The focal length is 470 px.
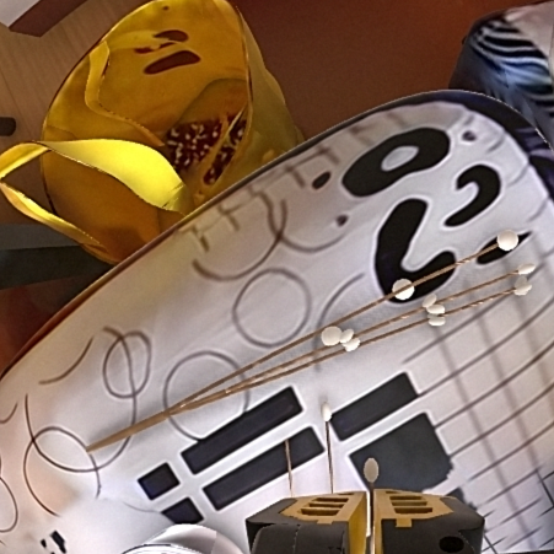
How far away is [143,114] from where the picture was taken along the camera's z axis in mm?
451

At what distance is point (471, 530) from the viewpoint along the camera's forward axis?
8.7cm

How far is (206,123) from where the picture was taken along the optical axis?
0.487m

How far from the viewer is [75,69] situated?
326mm

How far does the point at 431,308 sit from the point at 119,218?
0.336m

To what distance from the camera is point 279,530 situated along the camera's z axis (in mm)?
90

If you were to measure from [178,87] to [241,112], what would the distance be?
2.93 inches

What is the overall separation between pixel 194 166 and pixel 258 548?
0.448 meters

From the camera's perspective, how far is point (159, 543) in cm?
19.2

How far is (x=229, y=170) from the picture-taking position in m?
0.286

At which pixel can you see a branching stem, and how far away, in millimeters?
(509, 237), 178 millimeters

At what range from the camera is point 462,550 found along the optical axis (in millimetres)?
80

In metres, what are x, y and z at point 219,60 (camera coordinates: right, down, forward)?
(-0.066, -0.217, 0.439)

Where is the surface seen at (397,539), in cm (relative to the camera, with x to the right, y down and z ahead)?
(2.5, 5.7, 8.8)

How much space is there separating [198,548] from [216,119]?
0.411 meters
